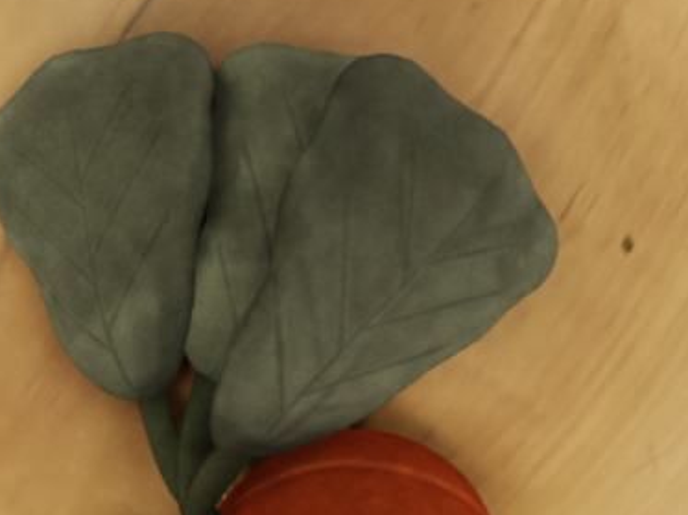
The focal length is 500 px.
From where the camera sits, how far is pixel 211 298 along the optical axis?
0.109 meters

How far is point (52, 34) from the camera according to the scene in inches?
3.93

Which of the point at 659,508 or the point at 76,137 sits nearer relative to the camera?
the point at 76,137

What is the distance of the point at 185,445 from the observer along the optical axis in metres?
0.101

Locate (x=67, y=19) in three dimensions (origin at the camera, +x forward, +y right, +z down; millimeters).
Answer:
(100, -66, -59)

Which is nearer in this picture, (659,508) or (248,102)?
(248,102)

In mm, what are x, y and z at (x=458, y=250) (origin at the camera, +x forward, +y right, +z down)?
(91, 21, -1)

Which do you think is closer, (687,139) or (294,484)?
(294,484)

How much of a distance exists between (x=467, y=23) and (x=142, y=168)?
0.273 feet

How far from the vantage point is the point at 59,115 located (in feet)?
0.310

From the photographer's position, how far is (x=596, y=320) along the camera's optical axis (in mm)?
132

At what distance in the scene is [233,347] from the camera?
0.081m

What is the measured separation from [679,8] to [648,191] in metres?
0.058

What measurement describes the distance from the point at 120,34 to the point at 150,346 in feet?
0.245

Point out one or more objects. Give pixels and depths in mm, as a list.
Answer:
- vegetable plushie (332, 257): 79 mm

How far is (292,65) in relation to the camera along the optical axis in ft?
0.337

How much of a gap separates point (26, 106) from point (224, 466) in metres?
0.092

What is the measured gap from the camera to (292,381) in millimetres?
86
